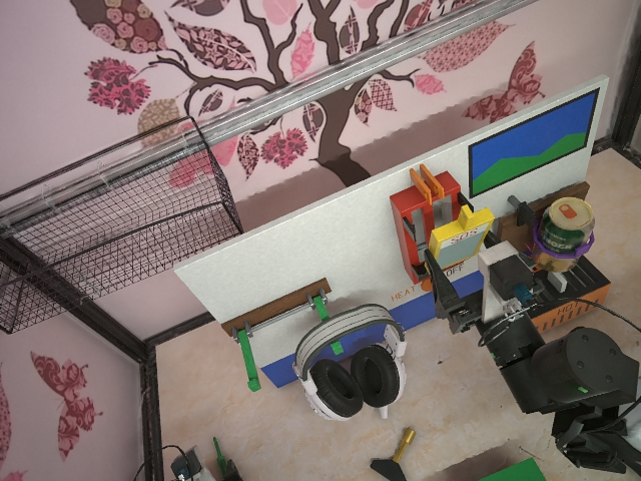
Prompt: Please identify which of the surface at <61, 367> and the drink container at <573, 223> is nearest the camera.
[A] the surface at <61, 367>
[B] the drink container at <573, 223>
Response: B

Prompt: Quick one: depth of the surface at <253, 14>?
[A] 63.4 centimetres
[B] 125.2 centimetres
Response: A

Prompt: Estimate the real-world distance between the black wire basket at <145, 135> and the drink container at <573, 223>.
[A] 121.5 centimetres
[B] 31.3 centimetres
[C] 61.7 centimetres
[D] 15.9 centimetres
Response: C

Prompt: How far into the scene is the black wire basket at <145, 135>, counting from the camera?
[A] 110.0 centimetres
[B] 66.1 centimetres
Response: B

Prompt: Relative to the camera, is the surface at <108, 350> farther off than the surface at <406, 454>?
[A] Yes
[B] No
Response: A

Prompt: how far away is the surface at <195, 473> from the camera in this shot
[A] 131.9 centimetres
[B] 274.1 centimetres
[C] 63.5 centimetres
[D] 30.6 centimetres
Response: C

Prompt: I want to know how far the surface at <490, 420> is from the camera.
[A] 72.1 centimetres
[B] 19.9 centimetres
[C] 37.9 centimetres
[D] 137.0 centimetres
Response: A

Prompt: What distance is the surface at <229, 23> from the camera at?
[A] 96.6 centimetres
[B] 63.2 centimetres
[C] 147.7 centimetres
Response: B

